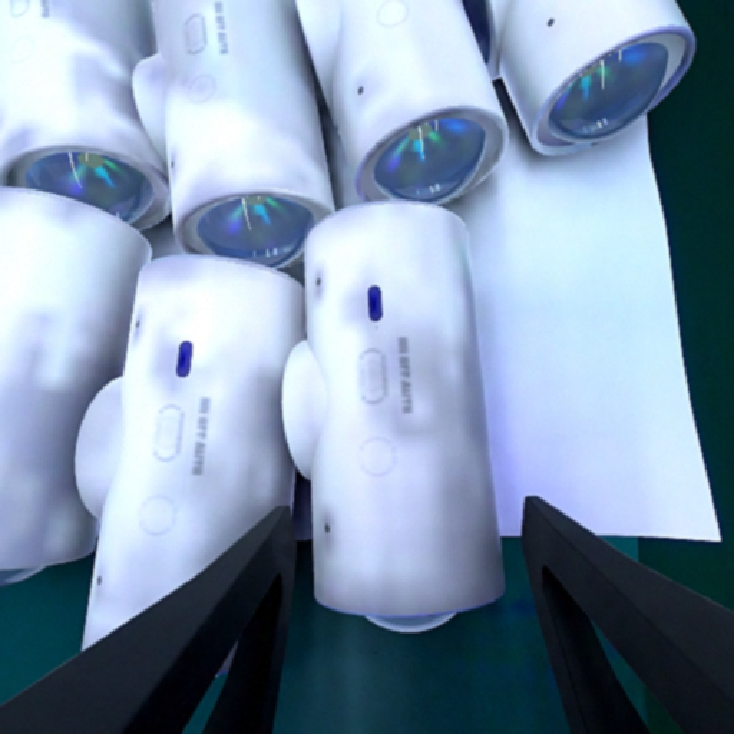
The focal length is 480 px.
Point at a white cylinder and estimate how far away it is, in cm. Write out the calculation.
Position in the image: (387, 502)
Opposite edges: (362, 203), (407, 632)
Size in the image = √((407 − 362)² + (632 − 203)²) = 431 px
Physical size ≈ 10.1 cm
Depth = focal length × physical size / size in the image = 480 × 10.1 / 431 = 11.2 cm
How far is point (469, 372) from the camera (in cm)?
11.6
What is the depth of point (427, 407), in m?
0.108
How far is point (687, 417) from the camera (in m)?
0.149
